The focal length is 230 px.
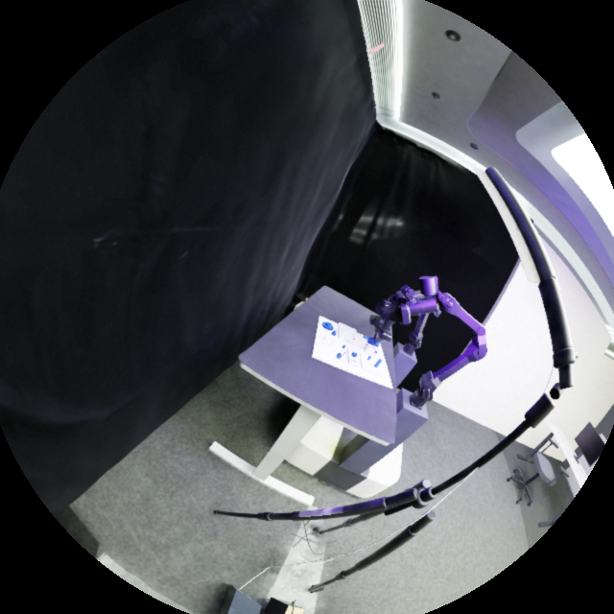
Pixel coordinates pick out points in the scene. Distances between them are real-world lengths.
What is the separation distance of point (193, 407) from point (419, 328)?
4.940 ft

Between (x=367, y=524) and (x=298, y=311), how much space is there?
56.79 inches

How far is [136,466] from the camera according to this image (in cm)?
74.4

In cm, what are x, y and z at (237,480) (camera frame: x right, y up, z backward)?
(-39.4, -98.0, -97.9)

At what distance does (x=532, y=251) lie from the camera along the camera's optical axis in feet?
0.926

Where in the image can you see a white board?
(360, 367)

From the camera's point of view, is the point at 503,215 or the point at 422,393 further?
the point at 422,393

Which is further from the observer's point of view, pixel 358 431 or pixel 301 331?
pixel 301 331

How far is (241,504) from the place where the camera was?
855 mm

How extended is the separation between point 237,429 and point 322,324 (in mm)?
908

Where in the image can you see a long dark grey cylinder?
[515, 222]

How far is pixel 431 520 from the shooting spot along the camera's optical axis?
29.5cm

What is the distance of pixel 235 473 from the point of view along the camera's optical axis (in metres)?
1.012

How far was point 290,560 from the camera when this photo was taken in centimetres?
62.5

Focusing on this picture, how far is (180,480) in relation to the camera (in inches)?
32.41

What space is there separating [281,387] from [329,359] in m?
0.287

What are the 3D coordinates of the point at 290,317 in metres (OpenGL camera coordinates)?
(-0.080, -0.048, -1.079)

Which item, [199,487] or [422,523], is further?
[199,487]

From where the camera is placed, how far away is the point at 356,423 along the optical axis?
642 millimetres
